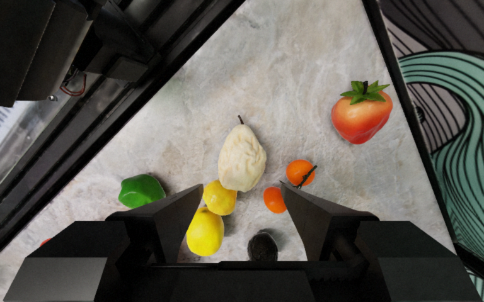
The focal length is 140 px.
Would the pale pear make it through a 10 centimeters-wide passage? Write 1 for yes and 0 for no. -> 1
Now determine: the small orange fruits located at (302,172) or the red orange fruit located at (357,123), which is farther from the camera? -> small orange fruits
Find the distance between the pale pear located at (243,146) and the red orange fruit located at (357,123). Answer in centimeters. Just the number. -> 13.5
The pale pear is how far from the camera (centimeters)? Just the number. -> 17.3
